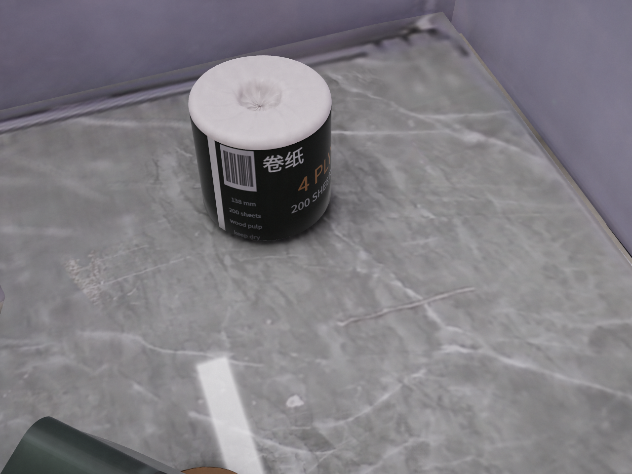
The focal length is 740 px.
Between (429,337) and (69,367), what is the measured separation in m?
0.247

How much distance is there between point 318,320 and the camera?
525 millimetres

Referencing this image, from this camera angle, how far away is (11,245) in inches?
22.24

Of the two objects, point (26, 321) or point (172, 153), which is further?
point (172, 153)

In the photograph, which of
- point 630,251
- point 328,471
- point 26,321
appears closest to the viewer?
point 328,471

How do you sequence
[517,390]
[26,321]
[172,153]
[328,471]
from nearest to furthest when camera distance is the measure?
1. [328,471]
2. [517,390]
3. [26,321]
4. [172,153]

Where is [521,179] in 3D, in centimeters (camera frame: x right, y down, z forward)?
(16.9, -4.7, 60.9)

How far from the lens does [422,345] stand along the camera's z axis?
51.2cm

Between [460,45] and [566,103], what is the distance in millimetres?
148

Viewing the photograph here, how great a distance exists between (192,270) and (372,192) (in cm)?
15.9

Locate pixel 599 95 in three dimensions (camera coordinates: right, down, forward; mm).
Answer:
(217, -108, 565)

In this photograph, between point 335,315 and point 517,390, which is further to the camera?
point 335,315

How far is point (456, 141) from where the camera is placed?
25.03 inches

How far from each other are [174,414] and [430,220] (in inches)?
9.63

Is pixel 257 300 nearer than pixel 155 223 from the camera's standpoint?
Yes

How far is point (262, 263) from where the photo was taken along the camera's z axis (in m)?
0.555

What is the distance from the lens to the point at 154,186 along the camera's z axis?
0.602 m

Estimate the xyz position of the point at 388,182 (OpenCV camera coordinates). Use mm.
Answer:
(60, -45, 606)

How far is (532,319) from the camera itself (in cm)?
52.6

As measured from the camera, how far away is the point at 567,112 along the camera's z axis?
61.0cm

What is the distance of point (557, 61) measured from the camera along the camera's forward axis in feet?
1.986

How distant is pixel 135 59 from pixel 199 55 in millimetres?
60

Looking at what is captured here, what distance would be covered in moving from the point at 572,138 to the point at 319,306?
261 millimetres
